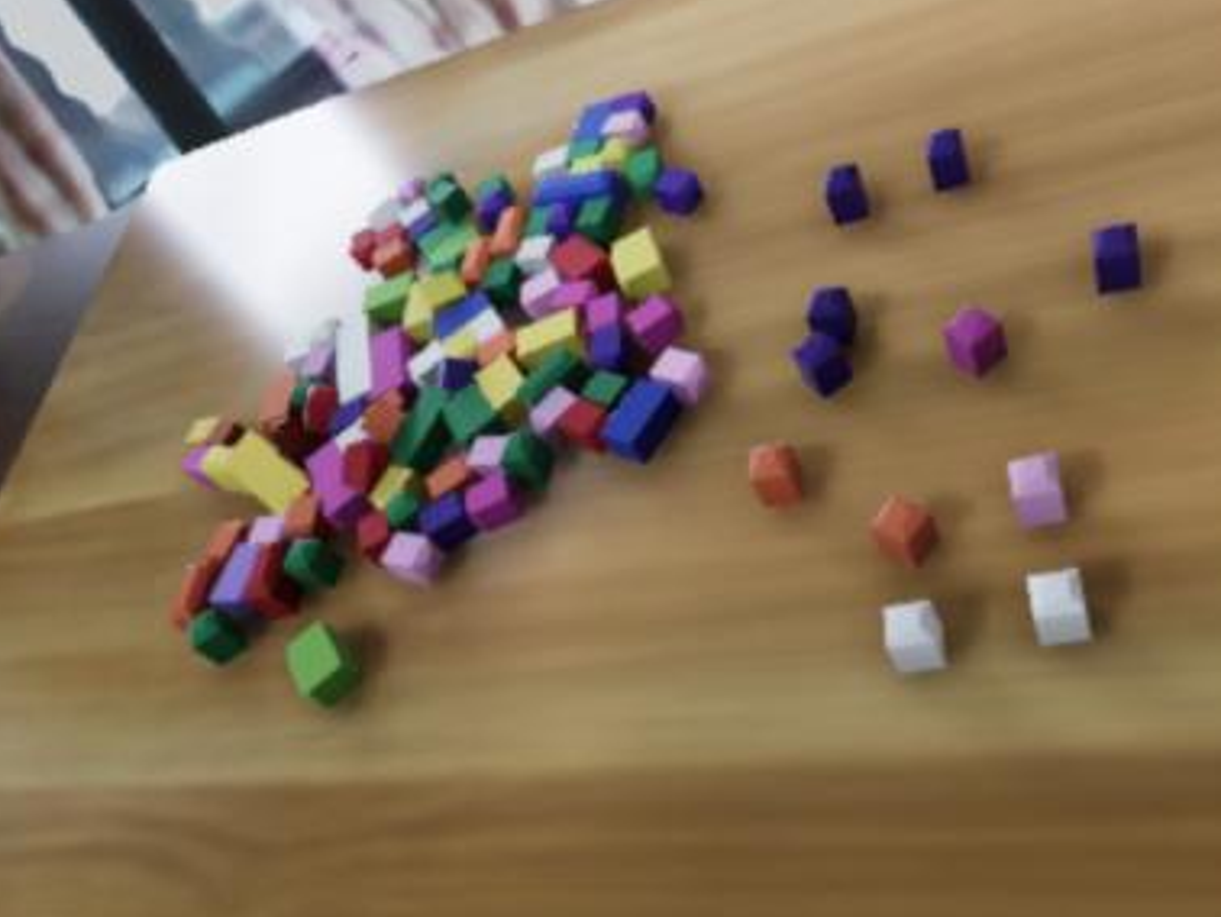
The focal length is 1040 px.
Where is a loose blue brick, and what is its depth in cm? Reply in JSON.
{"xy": [657, 408], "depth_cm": 22.8}
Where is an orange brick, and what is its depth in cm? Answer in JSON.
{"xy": [899, 537], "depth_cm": 18.4}
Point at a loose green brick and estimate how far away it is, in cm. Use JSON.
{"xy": [563, 360], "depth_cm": 24.4}
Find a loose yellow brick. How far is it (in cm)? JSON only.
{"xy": [266, 482], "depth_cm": 26.4}
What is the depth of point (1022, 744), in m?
0.17
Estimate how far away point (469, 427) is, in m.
0.25
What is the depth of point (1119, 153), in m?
0.23
